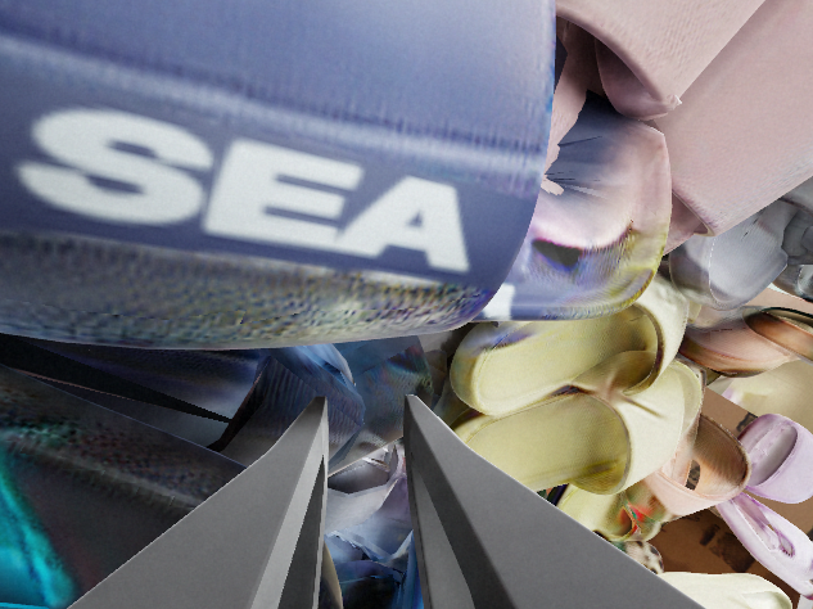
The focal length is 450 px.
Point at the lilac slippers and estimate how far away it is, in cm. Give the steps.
Location: (805, 467)
Edge pixels: (748, 491), (808, 431)
Apparent size = √((808 − 748)² + (491 − 431)²) = 85 px
Physical size ≈ 9.3 cm
Depth = focal length × physical size ÷ apparent size = 450 × 9.3 ÷ 85 = 49.2 cm
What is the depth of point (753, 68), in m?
0.17
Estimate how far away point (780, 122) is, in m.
0.17
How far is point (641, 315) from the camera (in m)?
0.38
